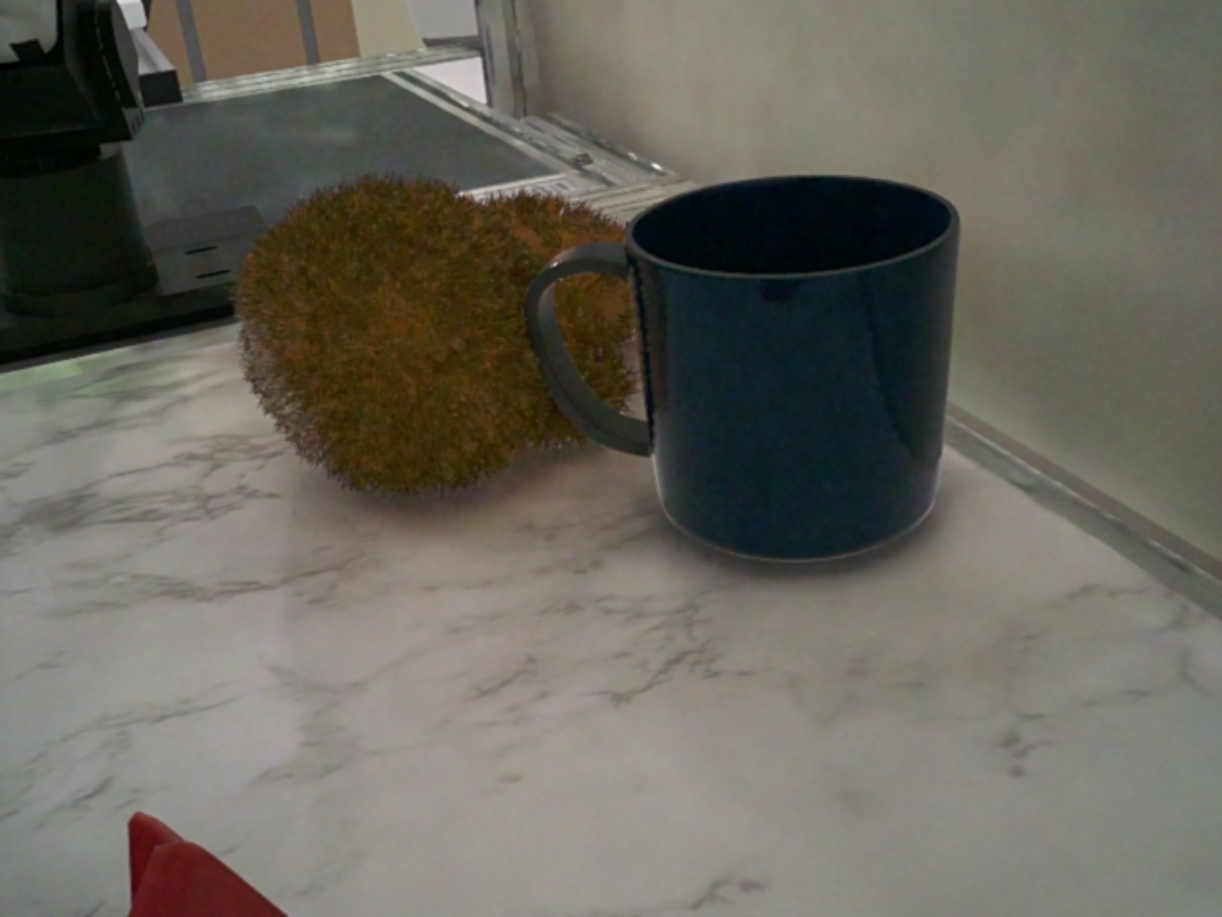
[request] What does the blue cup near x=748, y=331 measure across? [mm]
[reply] 120
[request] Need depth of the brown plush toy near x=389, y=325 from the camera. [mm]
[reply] 384
